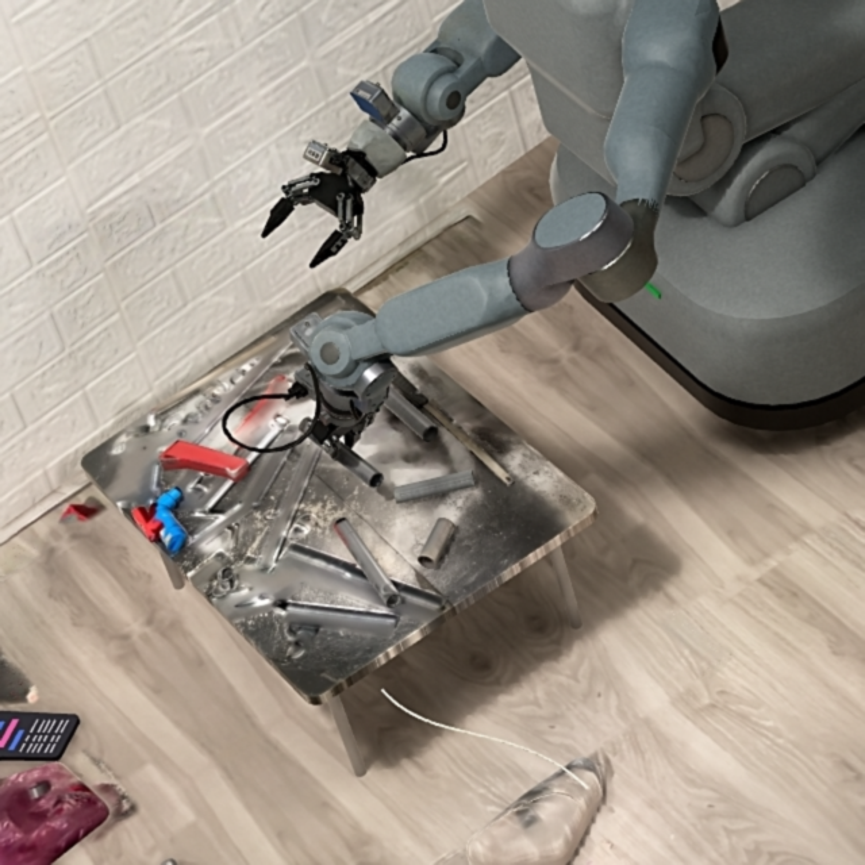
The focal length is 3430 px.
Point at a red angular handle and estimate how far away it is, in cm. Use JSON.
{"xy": [192, 456], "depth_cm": 446.8}
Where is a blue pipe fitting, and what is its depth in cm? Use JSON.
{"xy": [160, 512], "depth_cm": 439.9}
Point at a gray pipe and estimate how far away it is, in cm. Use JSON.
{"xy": [362, 471], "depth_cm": 431.2}
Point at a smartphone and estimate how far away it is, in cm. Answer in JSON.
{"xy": [25, 735], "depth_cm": 454.3}
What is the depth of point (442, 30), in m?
4.60
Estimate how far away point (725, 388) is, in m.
4.55
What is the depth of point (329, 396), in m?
4.13
